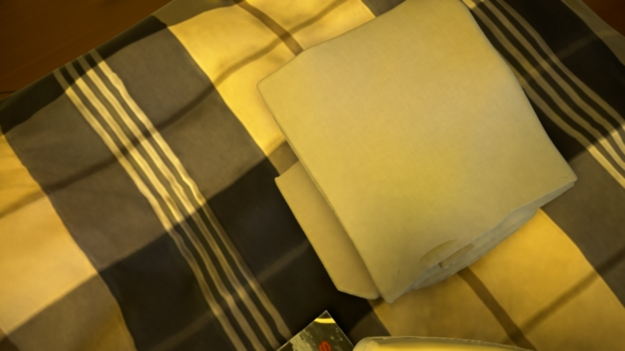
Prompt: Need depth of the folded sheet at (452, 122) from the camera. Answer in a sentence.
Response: I'd estimate 0.424 metres.

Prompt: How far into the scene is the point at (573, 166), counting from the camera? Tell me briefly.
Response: Estimated at 0.429 metres.

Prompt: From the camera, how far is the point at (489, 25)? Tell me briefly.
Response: Somewhere near 0.467 metres.

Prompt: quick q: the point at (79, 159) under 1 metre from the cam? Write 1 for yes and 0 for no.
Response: 1

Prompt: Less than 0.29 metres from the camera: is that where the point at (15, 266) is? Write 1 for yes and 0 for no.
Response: 0

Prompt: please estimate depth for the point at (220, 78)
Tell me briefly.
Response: Roughly 0.447 metres from the viewpoint.

